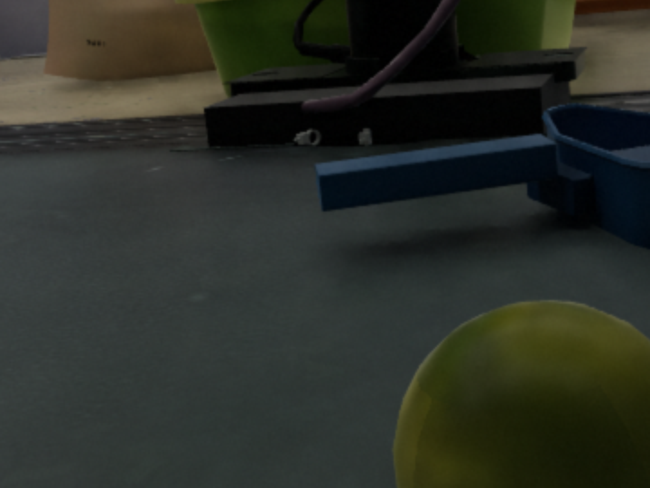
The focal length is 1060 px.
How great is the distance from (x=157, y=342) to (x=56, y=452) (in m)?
0.062

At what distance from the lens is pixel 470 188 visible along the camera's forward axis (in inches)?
13.29

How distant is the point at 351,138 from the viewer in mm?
543

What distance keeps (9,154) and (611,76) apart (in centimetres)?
39.5

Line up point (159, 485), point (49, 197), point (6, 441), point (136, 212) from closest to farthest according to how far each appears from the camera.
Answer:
point (159, 485)
point (6, 441)
point (136, 212)
point (49, 197)

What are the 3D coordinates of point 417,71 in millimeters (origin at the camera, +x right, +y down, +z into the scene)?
(51, -94, 574)

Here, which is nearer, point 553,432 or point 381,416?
point 553,432

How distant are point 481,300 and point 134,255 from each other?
0.140 metres

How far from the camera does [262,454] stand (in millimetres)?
213

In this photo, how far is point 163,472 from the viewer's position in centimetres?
21.0

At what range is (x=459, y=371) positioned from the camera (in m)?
0.140

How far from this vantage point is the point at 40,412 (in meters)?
0.246

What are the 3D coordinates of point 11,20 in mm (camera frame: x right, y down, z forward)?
(-478, -340, 1610)

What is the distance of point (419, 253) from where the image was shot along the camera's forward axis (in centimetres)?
33.5

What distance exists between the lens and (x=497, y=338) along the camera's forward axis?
14.1 centimetres

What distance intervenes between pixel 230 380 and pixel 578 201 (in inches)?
5.61

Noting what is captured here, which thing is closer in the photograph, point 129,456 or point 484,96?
point 129,456
